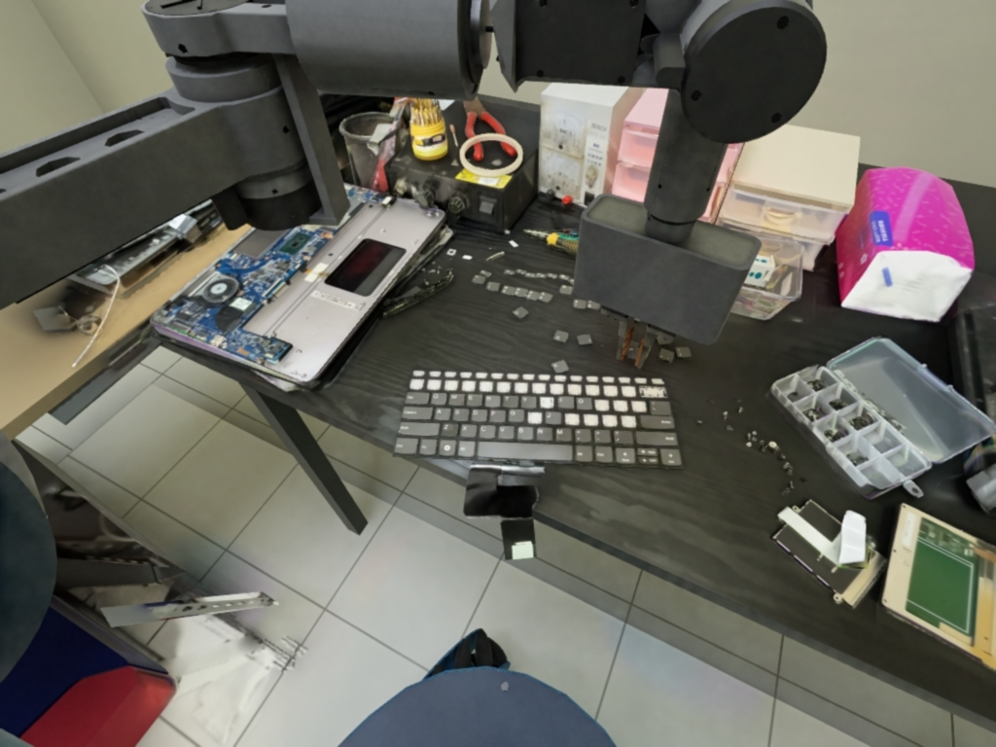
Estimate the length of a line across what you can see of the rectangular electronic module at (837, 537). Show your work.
Physical size ≈ 6.4 cm
Opposite edges: (806, 569), (859, 515)
Apparent size = √((859 − 806)² + (569 − 515)²) = 76 px
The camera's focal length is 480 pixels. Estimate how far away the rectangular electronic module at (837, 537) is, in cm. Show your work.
Distance from the camera = focal length × physical size ÷ apparent size = 480 × 6.4 ÷ 76 = 40.4 cm
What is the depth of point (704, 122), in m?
0.24
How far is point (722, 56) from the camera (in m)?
0.21
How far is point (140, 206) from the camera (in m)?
0.28
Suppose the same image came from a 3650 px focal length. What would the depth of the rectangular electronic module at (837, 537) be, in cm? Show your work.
Distance from the camera = focal length × physical size ÷ apparent size = 3650 × 6.4 ÷ 76 = 307.4 cm
